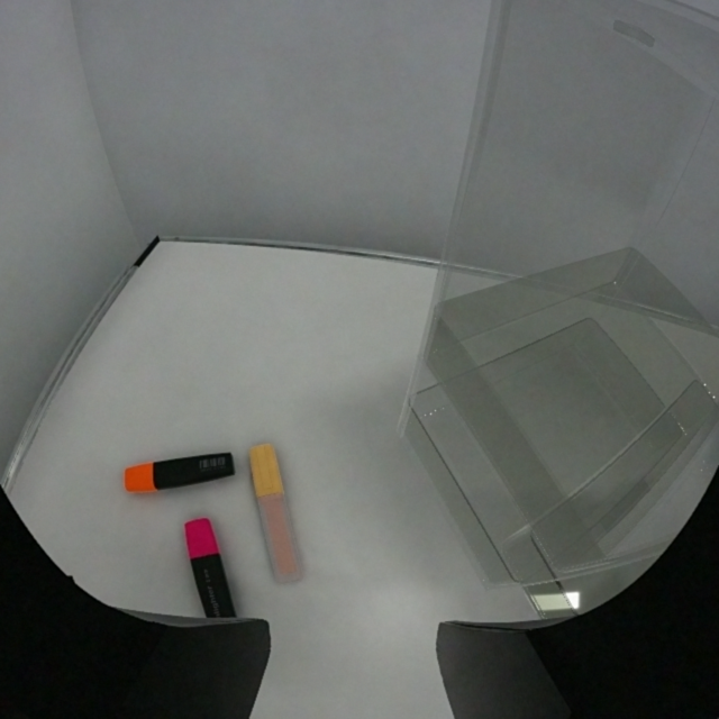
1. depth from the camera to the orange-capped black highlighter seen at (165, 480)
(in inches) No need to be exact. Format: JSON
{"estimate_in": 11}
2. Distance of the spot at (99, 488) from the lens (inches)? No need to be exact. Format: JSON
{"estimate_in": 11}
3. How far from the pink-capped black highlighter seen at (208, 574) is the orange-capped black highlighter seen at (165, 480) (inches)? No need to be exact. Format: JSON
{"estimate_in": 3}
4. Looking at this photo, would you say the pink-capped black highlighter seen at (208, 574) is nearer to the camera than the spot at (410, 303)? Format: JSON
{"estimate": true}
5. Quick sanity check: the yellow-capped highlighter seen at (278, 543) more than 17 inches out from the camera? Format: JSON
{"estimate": false}
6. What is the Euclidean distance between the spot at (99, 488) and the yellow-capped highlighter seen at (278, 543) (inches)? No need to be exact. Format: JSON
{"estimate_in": 7}
